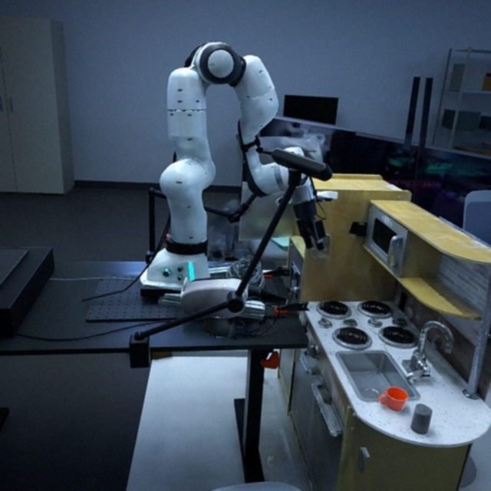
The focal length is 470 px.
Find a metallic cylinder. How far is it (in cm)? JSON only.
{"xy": [215, 331], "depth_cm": 130.5}
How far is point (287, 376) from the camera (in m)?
2.100
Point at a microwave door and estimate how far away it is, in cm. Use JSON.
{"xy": [384, 240], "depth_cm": 163.1}
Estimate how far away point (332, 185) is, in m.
1.851
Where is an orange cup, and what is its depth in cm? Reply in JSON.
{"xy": [397, 401], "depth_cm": 124.3}
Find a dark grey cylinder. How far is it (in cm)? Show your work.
Position in the image: (423, 425)
Endpoints: (418, 433), (425, 405)
Size in the image = √((425 - 418)² + (433 - 405)²) = 29 px
Real size ≈ 7.2 cm
Distance from the camera = focal length · real size / size in the image = 470 · 7.2 / 29 = 116.7 cm
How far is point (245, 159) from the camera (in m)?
1.451
